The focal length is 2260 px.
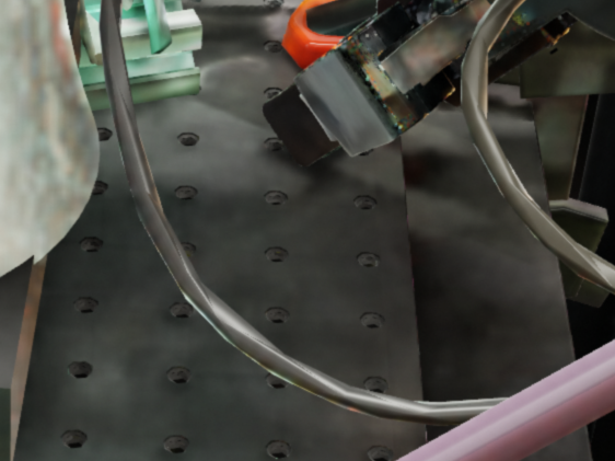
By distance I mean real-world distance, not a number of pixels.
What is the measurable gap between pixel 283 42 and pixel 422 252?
0.091 meters

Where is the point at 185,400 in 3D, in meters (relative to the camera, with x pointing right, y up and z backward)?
(-0.031, -0.043, -0.572)

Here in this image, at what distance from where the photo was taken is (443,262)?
64.3cm

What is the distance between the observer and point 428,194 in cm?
66.7

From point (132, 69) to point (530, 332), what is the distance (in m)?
0.144

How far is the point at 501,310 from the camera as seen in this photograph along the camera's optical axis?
0.628 meters

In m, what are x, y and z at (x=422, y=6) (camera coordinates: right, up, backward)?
(0.030, 0.058, -0.582)

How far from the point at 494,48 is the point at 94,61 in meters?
0.142

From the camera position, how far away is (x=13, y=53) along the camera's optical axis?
0.511 metres

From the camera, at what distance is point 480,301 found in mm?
630

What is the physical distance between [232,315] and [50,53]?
119mm

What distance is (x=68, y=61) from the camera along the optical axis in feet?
1.787

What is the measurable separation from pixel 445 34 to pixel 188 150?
0.126 metres

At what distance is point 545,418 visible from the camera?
0.164 meters

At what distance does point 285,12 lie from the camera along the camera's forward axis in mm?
715

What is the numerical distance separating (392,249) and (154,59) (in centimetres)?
9.9

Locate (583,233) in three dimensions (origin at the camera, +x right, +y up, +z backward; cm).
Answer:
(8.9, -0.1, -73.2)

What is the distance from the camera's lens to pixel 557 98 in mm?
708
